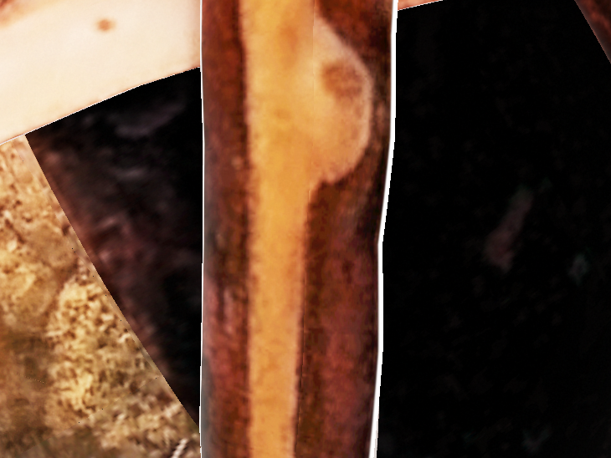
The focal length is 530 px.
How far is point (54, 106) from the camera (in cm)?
19.8
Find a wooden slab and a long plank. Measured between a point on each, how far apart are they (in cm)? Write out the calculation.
Wooden slab: at (280, 133), depth ≈ 17.8 cm
Long plank: at (16, 47), depth ≈ 20.5 cm
Gap across the image ≈ 11.7 cm
Depth gap = 20.5 - 17.8 = 2.7 cm
Distance = √(gap across the image² + depth gap²) = √(11.7² + 2.7²) = 12.0 cm
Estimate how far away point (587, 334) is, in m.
0.20
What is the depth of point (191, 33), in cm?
20.5
